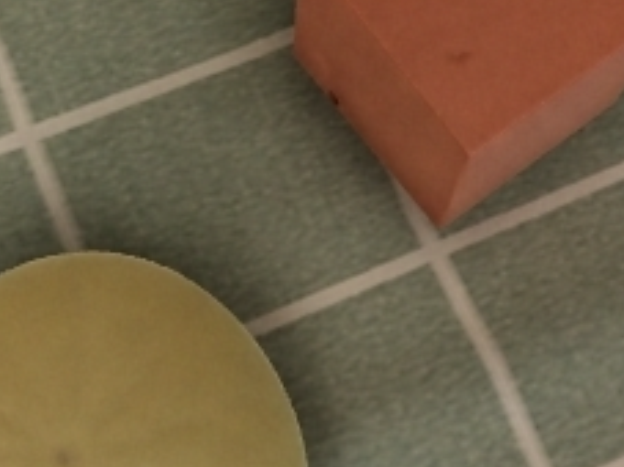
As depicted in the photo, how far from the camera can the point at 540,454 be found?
17.8 cm

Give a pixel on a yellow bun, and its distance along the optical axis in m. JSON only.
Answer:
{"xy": [59, 413], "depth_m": 0.138}

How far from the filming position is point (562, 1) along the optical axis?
15.9cm

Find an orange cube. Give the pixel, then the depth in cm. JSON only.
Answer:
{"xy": [457, 97], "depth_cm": 15.5}

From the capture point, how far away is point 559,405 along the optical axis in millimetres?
179

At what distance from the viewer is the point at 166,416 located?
14.0 cm

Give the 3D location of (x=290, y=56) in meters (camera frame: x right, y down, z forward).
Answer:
(-0.003, -0.027, 0.192)

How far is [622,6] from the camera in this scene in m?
0.159

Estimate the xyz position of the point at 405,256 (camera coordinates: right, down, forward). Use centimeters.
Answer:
(1.3, 0.3, 18.5)

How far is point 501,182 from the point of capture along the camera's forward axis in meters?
0.184

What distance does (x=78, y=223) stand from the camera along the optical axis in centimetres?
18.3

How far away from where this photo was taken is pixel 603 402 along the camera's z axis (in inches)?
7.09
